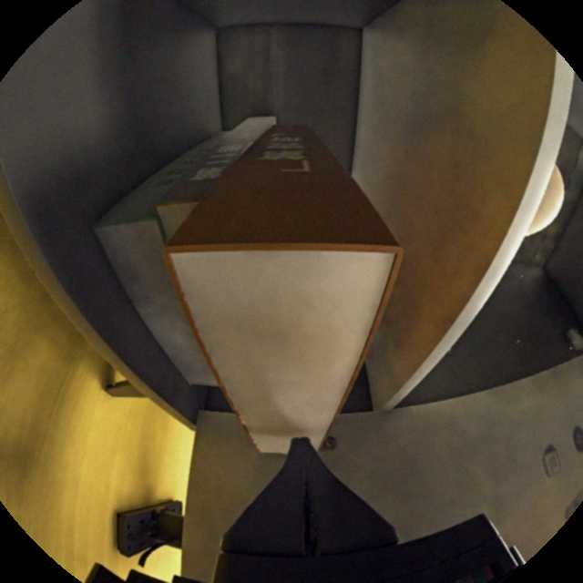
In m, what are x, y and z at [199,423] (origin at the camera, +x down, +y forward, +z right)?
(0.127, 0.205, -0.089)

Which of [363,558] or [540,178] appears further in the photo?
[540,178]

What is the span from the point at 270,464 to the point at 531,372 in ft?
1.32

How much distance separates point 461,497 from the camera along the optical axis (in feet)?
0.44

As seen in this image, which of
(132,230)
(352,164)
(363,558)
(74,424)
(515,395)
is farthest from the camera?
(352,164)

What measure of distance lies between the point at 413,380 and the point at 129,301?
0.20 m

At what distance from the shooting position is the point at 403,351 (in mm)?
180

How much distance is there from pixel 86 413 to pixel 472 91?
0.41m

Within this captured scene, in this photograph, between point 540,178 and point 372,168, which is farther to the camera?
point 372,168

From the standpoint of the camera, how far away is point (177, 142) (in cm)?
16.4

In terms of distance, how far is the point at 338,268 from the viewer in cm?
4.1

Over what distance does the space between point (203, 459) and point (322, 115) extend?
41.7 centimetres

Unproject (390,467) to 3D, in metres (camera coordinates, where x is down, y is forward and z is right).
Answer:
(0.159, 0.171, 0.089)

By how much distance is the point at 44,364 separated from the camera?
0.458ft

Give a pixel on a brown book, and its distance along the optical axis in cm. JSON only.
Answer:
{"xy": [291, 363], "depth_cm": 6.2}

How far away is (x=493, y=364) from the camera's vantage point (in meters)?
0.26

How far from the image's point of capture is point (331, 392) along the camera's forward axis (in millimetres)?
74

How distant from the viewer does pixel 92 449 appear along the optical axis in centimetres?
17.7
